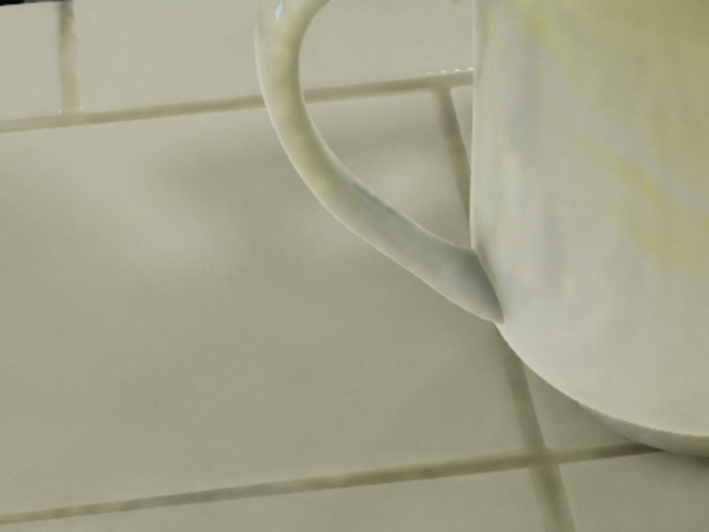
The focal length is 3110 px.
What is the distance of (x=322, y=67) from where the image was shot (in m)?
0.598

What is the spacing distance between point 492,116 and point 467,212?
0.088 metres

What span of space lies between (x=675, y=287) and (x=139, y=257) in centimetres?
12.4

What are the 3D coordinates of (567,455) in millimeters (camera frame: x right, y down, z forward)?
(35, 31, 506)

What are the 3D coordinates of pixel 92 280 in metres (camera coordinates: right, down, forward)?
(-0.046, 0.002, 0.548)

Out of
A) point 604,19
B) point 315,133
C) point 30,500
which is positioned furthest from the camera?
point 30,500

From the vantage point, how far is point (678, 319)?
0.467m

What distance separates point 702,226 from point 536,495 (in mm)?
64

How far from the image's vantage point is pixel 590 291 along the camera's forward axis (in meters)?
0.471

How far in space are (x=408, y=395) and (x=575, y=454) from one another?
0.031 meters

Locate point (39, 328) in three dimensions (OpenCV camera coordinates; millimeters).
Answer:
(-54, 11, 537)

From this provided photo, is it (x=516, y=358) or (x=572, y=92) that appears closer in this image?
(x=572, y=92)

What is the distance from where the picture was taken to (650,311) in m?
0.468

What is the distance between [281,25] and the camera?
18.05 inches

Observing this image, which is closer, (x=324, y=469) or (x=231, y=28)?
(x=324, y=469)

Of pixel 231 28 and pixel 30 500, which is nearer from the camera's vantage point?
pixel 30 500

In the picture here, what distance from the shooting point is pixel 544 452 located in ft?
1.662

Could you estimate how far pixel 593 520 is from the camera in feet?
1.616

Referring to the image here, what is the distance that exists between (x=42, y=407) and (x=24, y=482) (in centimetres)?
1.9

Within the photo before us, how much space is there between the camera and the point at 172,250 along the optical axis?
0.554m

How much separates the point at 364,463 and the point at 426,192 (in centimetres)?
7.5

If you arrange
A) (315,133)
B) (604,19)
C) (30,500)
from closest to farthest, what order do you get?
1. (604,19)
2. (315,133)
3. (30,500)

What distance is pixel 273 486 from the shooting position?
1.648 feet
